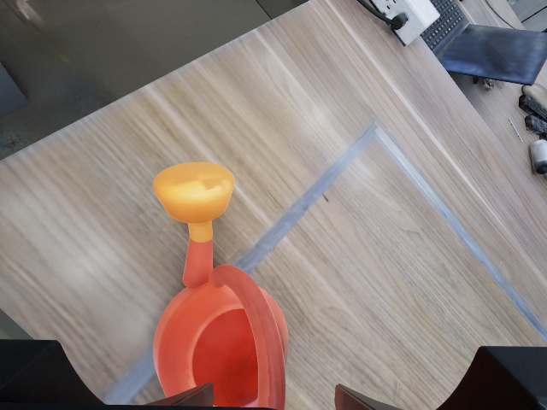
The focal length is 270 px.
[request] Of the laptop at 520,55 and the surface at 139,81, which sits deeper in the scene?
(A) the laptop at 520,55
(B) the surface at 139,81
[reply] B
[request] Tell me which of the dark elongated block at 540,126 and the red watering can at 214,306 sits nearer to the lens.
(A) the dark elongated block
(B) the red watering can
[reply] B
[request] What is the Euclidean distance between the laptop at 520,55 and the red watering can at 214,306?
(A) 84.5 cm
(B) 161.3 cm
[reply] A
